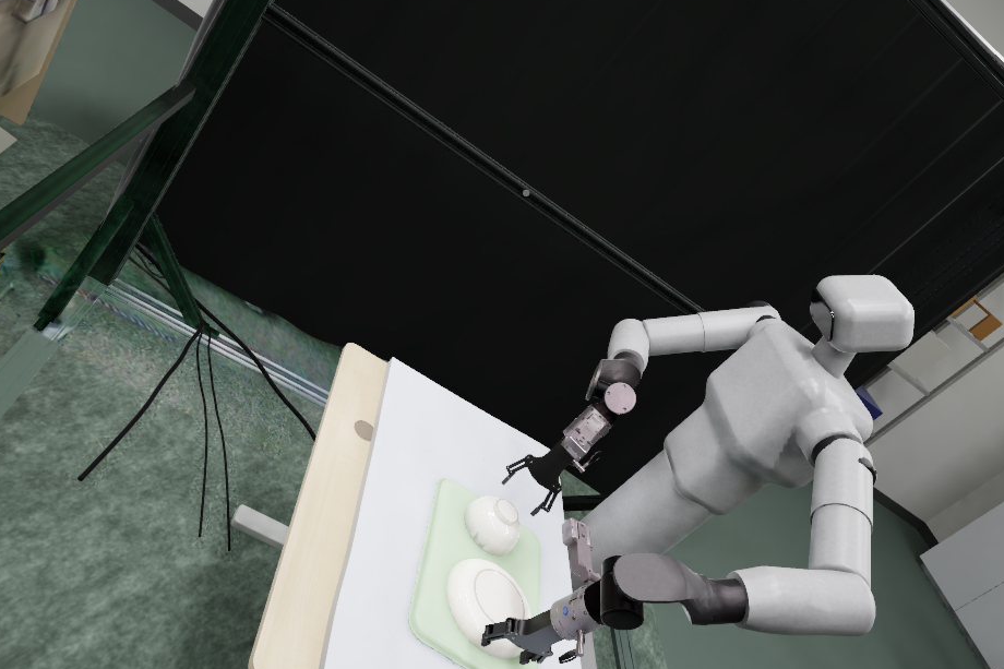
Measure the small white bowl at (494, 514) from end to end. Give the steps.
Physical size ~ 11.1 cm
Edge pixels: (472, 502), (515, 545)
Size in the image = sqrt((515 - 472)**2 + (545 - 502)**2) = 61 px
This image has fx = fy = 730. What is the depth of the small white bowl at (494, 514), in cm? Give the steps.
Distance from the camera = focal length * physical size / size in the image = 730 * 11.1 / 61 = 132.8 cm
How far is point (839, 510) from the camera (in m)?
1.15
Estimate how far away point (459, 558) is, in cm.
131.0
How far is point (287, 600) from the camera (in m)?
1.07
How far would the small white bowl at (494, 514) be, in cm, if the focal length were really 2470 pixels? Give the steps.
Distance from the camera = focal length * physical size / size in the image = 2470 * 11.1 / 61 = 449.5 cm
